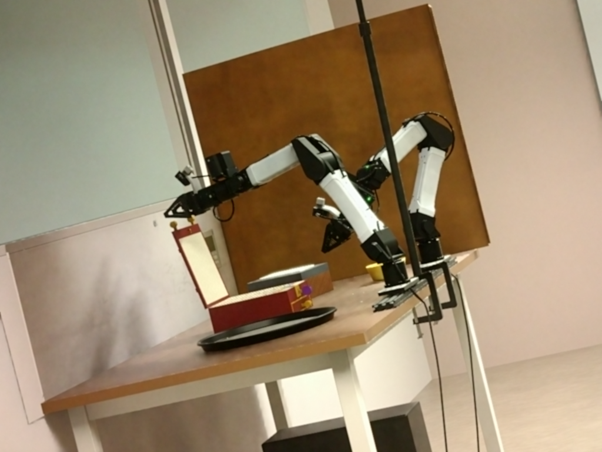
What's the camera depth reading for the spot at pixel (231,371)? No need to be exact. -> 4.0 m
From the spot at pixel (40,339), how far is the black tray @ (265,327)? No need to be exact. -> 0.6 m
How far back from the lens is the spot at pixel (428,268)? No need to be exact. -> 4.8 m
Find the depth of the black tray @ (265,327). No need to be exact. -> 4.5 m
What is the depth value of the spot at pixel (464,229)? No need to be exact. -> 5.4 m
